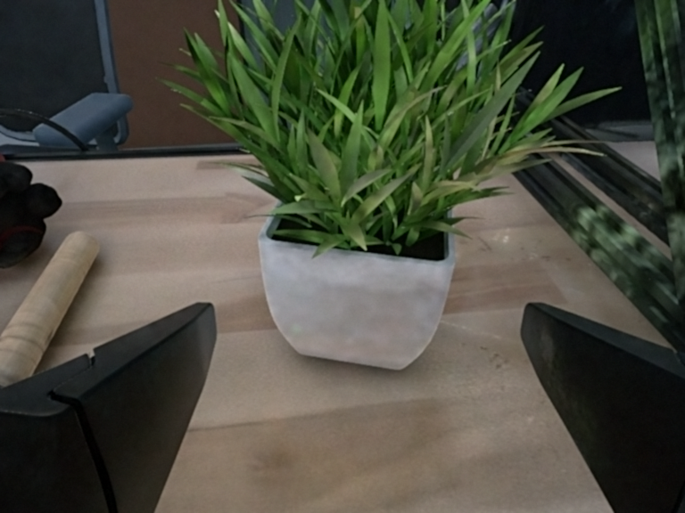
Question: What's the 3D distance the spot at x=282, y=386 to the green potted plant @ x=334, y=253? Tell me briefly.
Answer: My estimate is 2.8 in.

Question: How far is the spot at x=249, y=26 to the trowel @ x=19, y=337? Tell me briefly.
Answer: That's roughly 6.0 in.

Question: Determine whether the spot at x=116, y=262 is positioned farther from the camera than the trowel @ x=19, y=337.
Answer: Yes.

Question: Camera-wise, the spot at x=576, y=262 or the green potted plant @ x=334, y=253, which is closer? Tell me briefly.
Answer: Looks like the green potted plant @ x=334, y=253.

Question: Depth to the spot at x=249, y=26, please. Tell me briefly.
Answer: Around 4.2 in.

